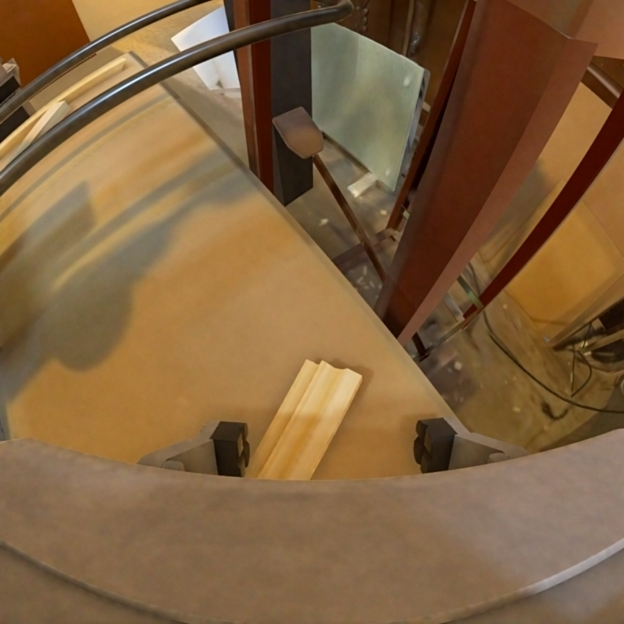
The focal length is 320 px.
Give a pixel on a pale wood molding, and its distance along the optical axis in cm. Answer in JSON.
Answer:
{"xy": [300, 456], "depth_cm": 11.0}

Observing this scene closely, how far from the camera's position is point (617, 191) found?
0.531 m

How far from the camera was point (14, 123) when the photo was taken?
0.967 ft

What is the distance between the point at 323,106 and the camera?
3.553 ft

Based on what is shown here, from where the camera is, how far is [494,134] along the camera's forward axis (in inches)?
3.65

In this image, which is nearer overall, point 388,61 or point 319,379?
point 319,379

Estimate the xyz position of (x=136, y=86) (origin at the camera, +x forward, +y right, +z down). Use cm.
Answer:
(9.3, -7.0, -9.0)

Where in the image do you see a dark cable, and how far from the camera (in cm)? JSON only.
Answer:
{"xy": [576, 403], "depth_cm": 69.2}

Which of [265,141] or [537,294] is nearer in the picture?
[265,141]

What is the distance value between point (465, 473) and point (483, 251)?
1.167 m

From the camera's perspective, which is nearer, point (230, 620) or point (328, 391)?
point (230, 620)

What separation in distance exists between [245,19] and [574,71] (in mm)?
243

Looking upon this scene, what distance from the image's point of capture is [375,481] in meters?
0.062

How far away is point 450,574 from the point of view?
34 millimetres

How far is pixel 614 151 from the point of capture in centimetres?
22.6

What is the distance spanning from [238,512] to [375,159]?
3.895ft

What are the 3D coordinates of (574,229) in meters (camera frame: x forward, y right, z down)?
(0.696, 0.758, -0.239)

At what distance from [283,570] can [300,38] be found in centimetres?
85.9

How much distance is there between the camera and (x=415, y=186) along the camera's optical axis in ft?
2.459
